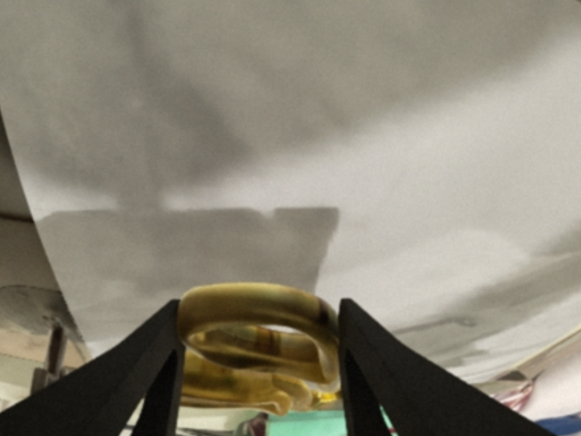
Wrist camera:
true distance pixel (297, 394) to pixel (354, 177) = 3.8 inches
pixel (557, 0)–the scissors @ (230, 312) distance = 4.4 inches
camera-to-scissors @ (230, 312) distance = 3.8 inches
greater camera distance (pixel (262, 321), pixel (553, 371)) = pixel (553, 371)
